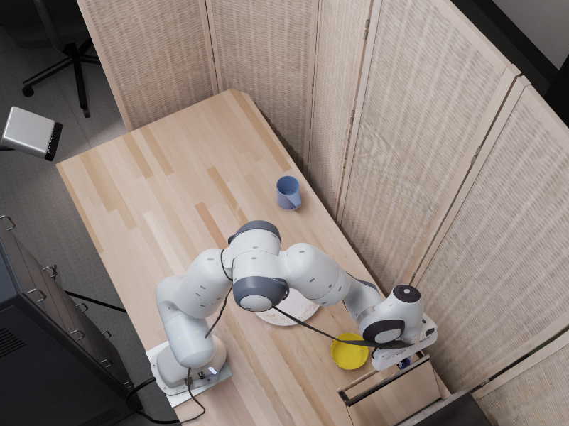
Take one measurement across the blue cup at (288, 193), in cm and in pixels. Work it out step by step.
True size ~ 11.9 cm
Edge pixels: (288, 175), (288, 209)
Size in pixels = 209 - 175 = 34 px
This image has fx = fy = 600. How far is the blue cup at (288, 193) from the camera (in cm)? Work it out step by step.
Depth = focal length * true size / size in pixels = 600 * 11.9 / 34 = 210.0 cm
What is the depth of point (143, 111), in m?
2.231
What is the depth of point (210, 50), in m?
2.153
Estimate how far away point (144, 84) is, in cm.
211.9
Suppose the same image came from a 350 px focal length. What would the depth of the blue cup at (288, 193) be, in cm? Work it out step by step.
Depth = focal length * true size / size in pixels = 350 * 11.9 / 34 = 122.5 cm
